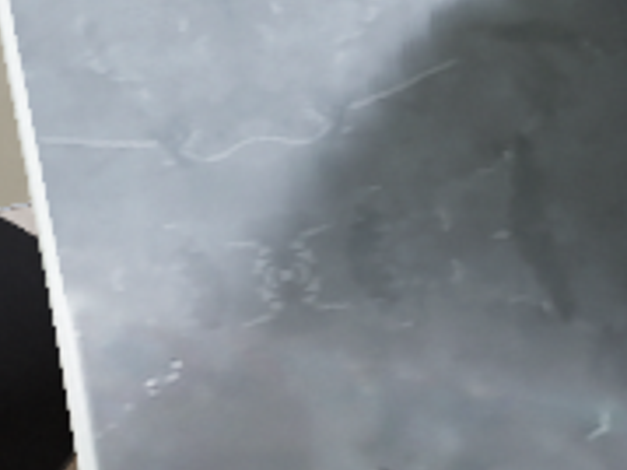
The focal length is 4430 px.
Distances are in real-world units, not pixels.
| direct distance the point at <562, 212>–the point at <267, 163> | 6.9 centimetres |
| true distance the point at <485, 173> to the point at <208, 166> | 6.4 centimetres |
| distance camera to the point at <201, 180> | 102.0 centimetres |
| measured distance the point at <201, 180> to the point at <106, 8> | 5.4 centimetres |
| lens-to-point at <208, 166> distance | 102.2 centimetres |
